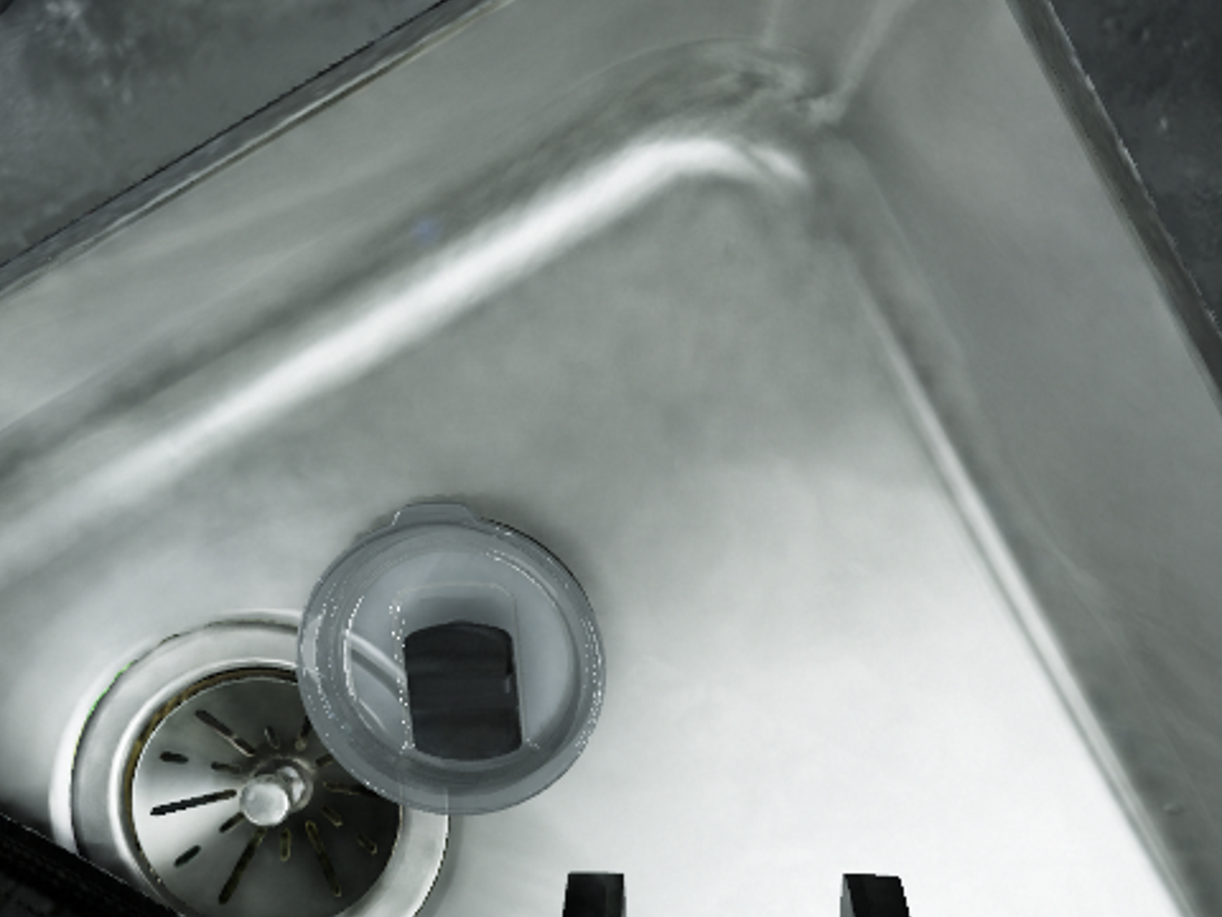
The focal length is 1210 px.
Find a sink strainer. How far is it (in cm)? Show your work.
Position in the image: (258, 836)
Edges: (170, 710), (340, 914)
Span in the image = sqrt((340 - 170)**2 + (914 - 710)**2) = 266 px
Real span ~ 8.3 cm
Depth = focal length * real span / span in the image = 1210 * 8.3 / 266 = 37.8 cm
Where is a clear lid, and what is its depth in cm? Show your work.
Position in the image: (482, 668)
Edges: (341, 553), (562, 774)
Span in the image = sqrt((562 - 341)**2 + (774 - 553)**2) = 313 px
Real span ~ 8.8 cm
Depth = focal length * real span / span in the image = 1210 * 8.8 / 313 = 34.0 cm
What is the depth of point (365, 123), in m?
0.253
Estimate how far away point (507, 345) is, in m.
0.351
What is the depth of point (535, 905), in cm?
37.4
